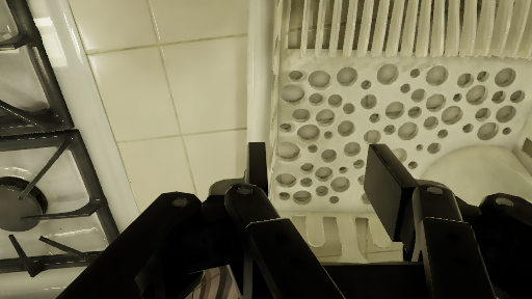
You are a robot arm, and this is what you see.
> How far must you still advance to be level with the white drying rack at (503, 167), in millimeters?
253 millimetres
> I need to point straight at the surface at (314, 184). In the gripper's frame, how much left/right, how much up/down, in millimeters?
right: 53 millimetres, down: 182 millimetres
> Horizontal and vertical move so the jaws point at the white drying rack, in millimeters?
right: 253 millimetres, down: 135 millimetres
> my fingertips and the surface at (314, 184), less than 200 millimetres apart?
no
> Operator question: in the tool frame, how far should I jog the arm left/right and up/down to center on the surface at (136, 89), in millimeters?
left: 153 millimetres, down: 60 millimetres
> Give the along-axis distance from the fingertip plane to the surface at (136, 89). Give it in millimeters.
316 millimetres
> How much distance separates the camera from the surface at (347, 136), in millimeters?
496 millimetres
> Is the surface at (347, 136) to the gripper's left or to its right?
right
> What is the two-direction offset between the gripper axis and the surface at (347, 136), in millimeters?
right: 88 millimetres, down: 114 millimetres
